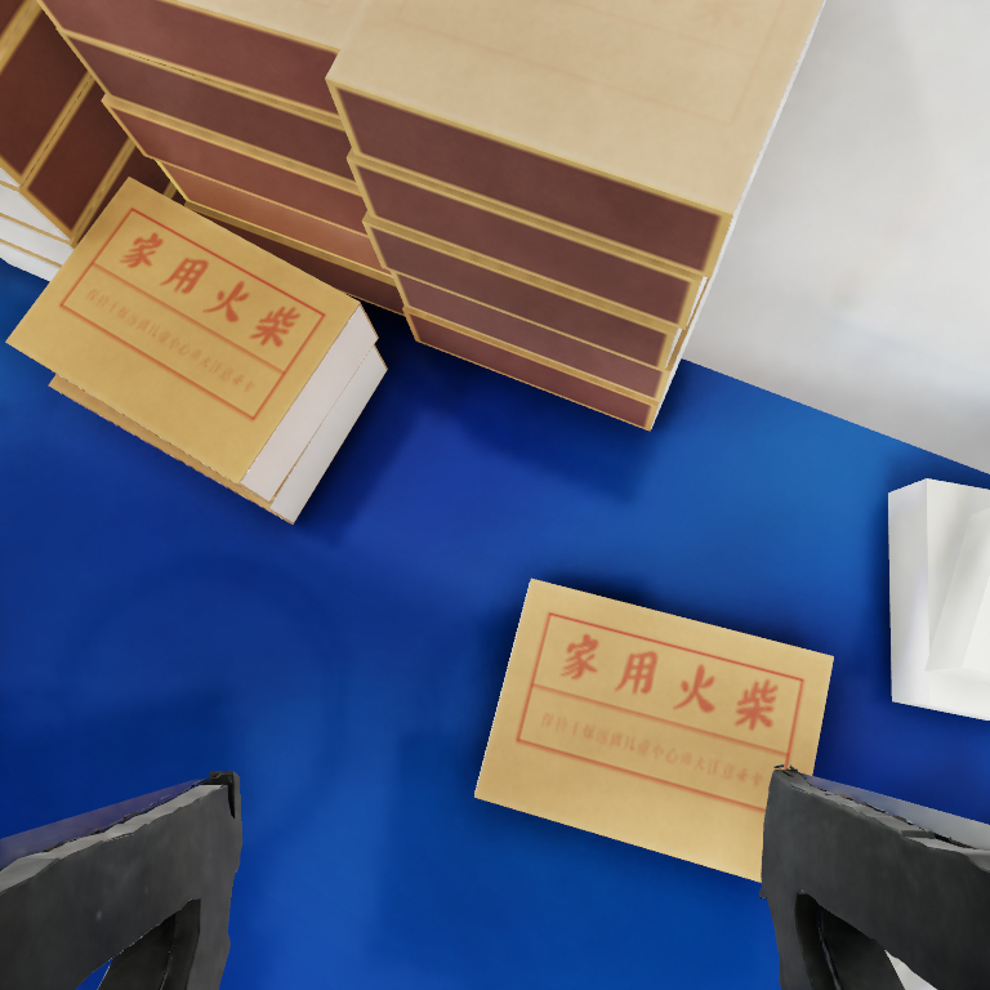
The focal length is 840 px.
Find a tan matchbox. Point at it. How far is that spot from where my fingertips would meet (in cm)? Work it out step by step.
Where the fingertips would meet: at (498, 826), depth ~ 9.3 cm
Tan matchbox: at (623, 756), depth ~ 13.2 cm
Forward = object depth - fingertip depth = 13.2 - 9.3 = 3.9 cm
Right of the fingertips ~ 2.0 cm
Down from the fingertips ~ 0.4 cm
Total distance = sqrt(forward**2 + right**2 + down**2) = sqrt(3.9**2 + 2.0**2 + 0.4**2) = 4.4 cm
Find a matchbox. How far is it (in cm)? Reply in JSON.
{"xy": [325, 203], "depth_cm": 13.5}
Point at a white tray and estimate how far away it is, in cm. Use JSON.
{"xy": [931, 508], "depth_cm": 13.8}
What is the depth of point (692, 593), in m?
0.152
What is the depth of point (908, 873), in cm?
6.0
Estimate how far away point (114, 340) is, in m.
0.140
